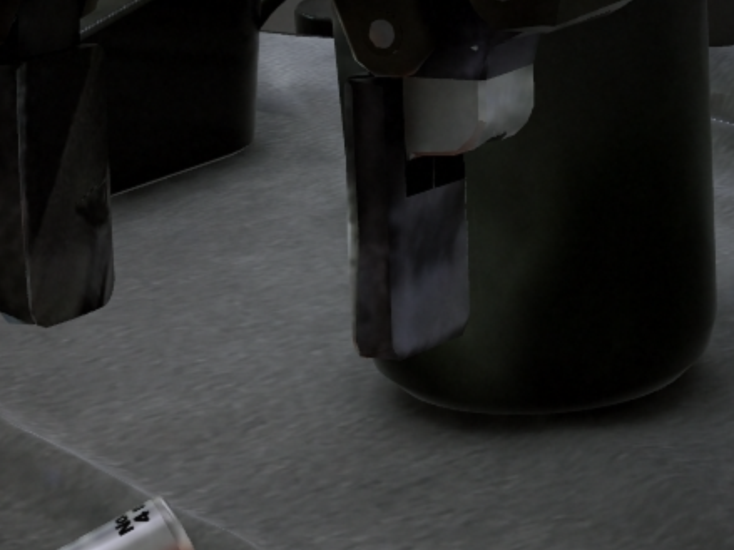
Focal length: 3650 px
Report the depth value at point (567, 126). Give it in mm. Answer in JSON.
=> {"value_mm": 763}
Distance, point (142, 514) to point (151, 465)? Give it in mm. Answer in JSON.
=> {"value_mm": 248}
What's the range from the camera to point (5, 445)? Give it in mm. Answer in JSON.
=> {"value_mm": 792}
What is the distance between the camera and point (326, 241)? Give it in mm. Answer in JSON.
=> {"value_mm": 943}
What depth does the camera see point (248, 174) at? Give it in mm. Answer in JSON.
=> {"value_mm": 1010}
